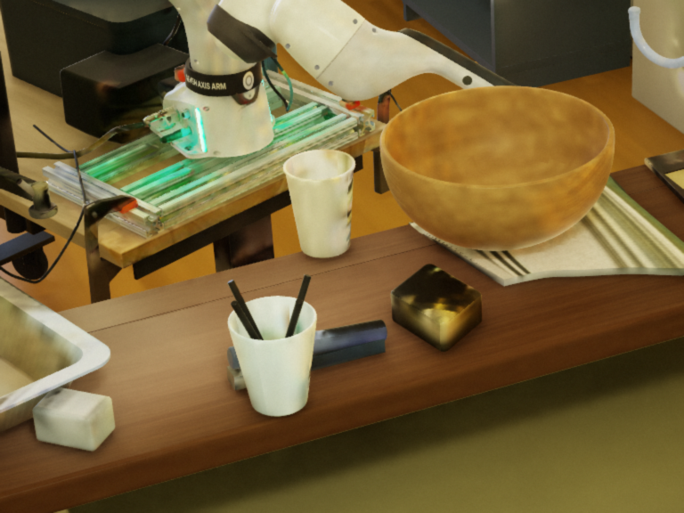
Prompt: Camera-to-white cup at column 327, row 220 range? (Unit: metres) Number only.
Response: 2.5

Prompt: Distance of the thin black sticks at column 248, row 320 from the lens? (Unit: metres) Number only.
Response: 2.2

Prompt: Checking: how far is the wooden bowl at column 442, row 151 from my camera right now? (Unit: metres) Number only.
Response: 2.6

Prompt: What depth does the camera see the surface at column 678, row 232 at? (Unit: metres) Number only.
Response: 2.5

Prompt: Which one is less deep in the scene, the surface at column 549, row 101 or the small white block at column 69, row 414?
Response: small white block at column 69, row 414

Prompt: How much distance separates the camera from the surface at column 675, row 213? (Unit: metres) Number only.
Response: 2.6

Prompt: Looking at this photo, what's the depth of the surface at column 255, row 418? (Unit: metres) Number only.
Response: 2.2

